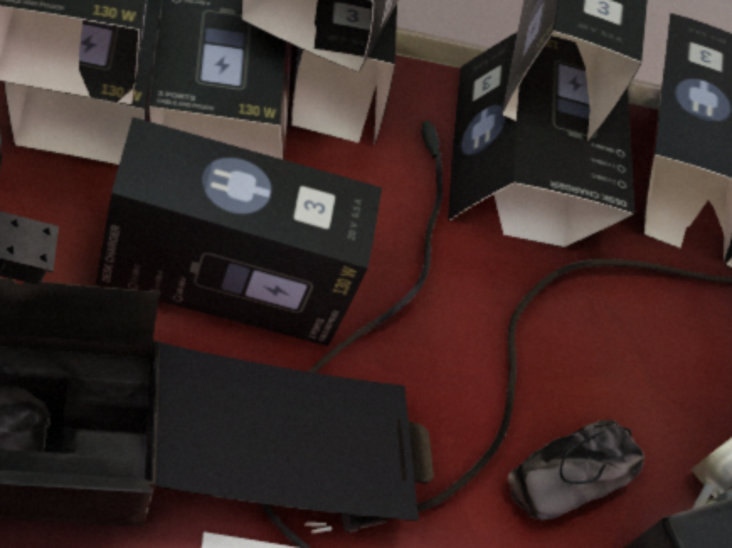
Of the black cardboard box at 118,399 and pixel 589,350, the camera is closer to the black cardboard box at 118,399.
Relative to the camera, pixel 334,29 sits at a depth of 87 cm.
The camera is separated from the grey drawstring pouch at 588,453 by 79 cm.
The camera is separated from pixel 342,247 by 75 cm.
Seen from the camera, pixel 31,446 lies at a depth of 68 cm.
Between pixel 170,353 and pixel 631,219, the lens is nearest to pixel 170,353.
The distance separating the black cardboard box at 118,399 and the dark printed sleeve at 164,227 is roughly 12 cm.
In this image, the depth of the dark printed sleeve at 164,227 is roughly 74 cm.
